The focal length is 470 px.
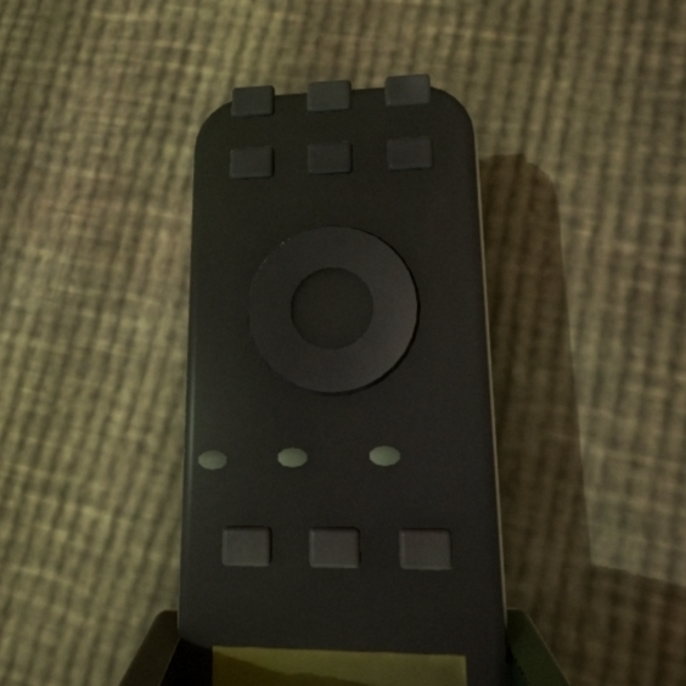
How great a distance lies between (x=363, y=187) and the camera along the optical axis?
0.081 metres

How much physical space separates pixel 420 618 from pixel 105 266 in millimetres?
109

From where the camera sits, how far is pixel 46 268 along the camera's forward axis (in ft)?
0.406

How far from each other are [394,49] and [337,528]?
0.385 ft

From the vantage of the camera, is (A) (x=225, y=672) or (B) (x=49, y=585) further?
(B) (x=49, y=585)

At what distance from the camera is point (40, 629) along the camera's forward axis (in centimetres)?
11.3

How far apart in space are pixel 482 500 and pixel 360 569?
22 mm

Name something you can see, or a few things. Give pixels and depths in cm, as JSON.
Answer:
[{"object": "long black remote control", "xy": [380, 237], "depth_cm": 8.0}]

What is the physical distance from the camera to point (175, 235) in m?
0.122

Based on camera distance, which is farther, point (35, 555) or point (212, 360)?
point (35, 555)

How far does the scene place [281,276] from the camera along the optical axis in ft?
0.259

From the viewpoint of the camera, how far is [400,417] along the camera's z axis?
76mm

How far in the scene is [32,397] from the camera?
0.394 feet

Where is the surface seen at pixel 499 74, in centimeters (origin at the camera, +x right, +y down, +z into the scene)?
(4.0, -6.8, 11.9)

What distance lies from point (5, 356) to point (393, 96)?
11.6 cm

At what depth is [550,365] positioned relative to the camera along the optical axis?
4.33 inches

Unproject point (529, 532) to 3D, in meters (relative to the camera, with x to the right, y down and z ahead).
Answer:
(0.041, 0.042, 0.106)

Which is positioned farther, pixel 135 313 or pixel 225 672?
pixel 135 313
